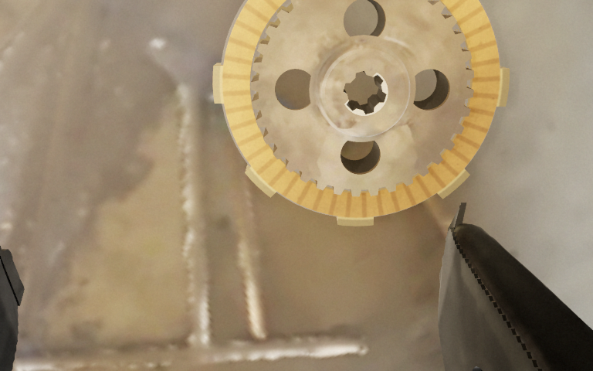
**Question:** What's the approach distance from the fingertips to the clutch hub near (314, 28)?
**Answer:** 16.8 cm

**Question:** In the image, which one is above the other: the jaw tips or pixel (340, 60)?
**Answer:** pixel (340, 60)

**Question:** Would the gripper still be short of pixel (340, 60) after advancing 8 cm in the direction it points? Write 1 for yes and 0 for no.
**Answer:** 1

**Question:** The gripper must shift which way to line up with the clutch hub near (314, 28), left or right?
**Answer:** right

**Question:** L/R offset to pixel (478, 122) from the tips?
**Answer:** right by 8.6 cm

